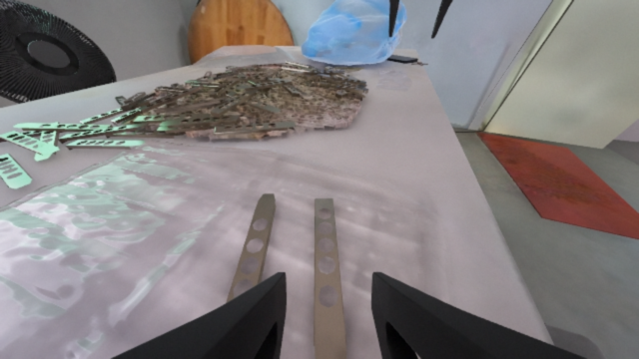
* **closer one (the spot at pixel column 476, row 294, the metal bracket at column 324, row 321):** The metal bracket at column 324, row 321
* **the perforated bracket at column 5, row 137 range from camera:** 11 inches
* **depth diff the spot at pixel column 317, row 57 - the spot at pixel column 128, row 298:** 23 inches
